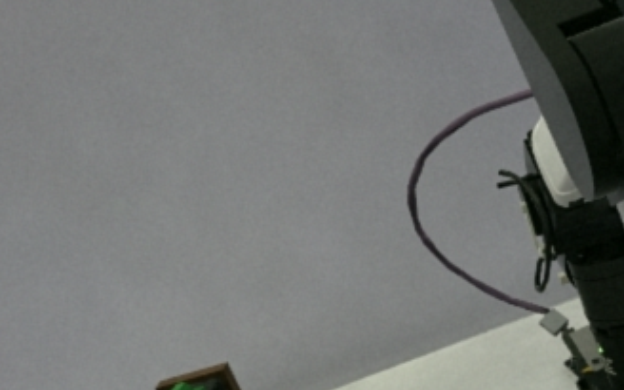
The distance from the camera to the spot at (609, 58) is 11.8 inches.
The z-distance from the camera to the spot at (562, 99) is 12.2 inches.
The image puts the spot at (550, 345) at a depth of 36.7 inches.
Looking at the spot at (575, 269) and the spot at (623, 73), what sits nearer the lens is the spot at (623, 73).
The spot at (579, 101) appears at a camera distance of 11.7 inches.
